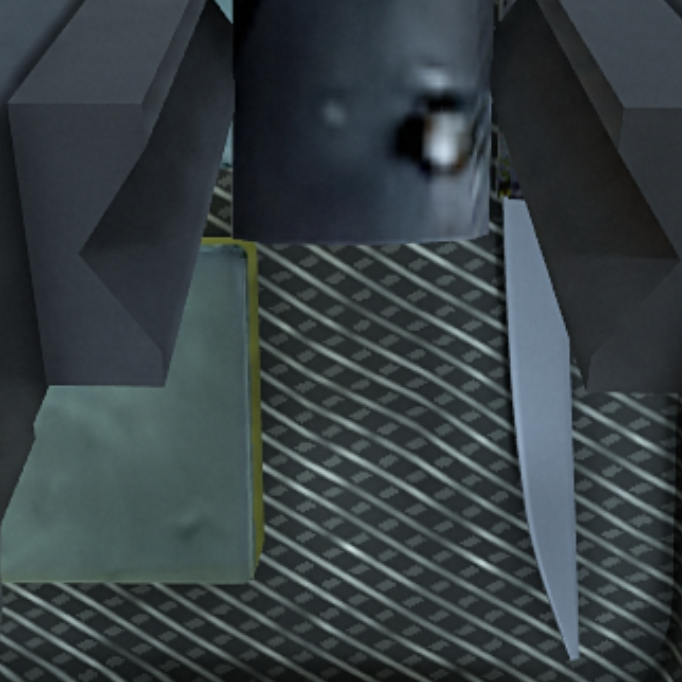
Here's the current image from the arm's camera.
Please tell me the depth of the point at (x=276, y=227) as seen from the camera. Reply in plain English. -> Around 10.8 cm.
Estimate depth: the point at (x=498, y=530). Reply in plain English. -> That's 25.6 cm.
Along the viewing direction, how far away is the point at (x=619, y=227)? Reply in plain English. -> It's about 7.2 cm away.
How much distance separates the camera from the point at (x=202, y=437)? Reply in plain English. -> 23.4 cm from the camera.
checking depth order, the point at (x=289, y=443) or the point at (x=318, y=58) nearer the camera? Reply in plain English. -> The point at (x=318, y=58) is nearer.
